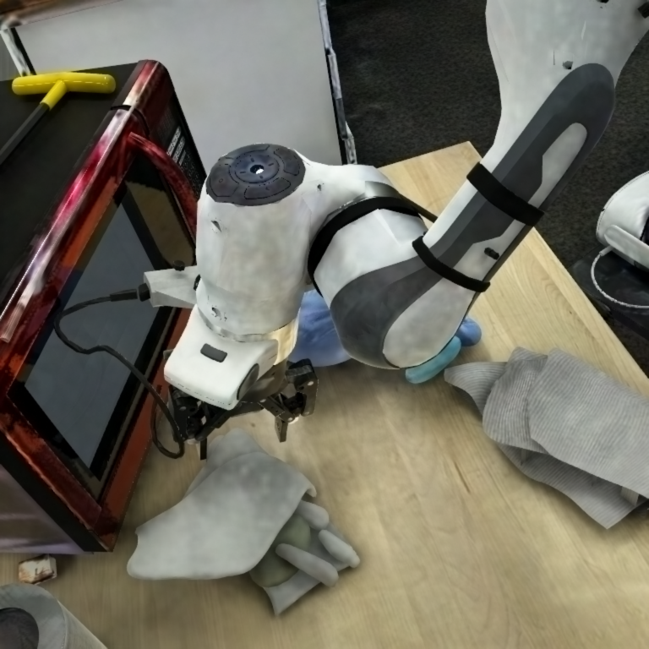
Operator: Estimate how far from the lens the light grey cloth at column 193, row 541 is. [inches] Tell me briefly.
Robot: 27.1 inches, roughly.
Operator: Estimate how far from the lens the grey folded cloth at column 538, row 420 is. [inches] Tell me briefly.
Robot: 28.5 inches, roughly.
Operator: Estimate how far from the lens the spot at column 398, row 231 is. [inches] Tell me briefly.
Robot: 21.6 inches, roughly.
Operator: Estimate how far from the lens the spot at column 226, row 386 is. [inches] Tell me briefly.
Robot: 23.2 inches, roughly.
Operator: Estimate how far from the lens the spot at column 208, row 322 is. [inches] Tell me briefly.
Robot: 24.0 inches, roughly.
Operator: Estimate how far from the lens the spot at column 641, row 322 is. [inches] Tell me briefly.
Robot: 39.3 inches, roughly.
